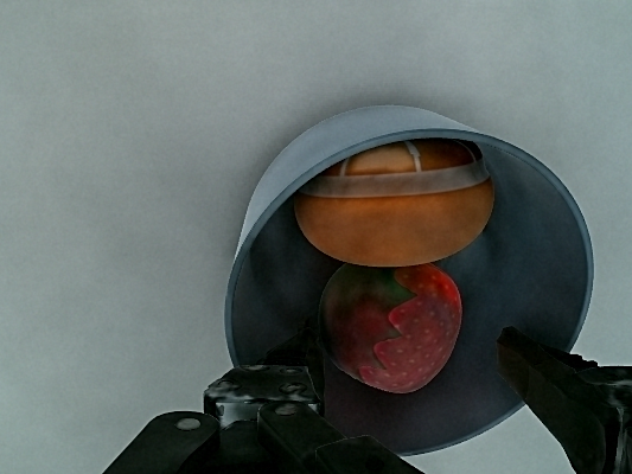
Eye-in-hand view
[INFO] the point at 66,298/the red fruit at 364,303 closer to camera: the red fruit at 364,303
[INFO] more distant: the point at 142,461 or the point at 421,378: the point at 421,378
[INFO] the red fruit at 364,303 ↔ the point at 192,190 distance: 0.07 meters
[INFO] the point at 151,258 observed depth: 0.20 meters
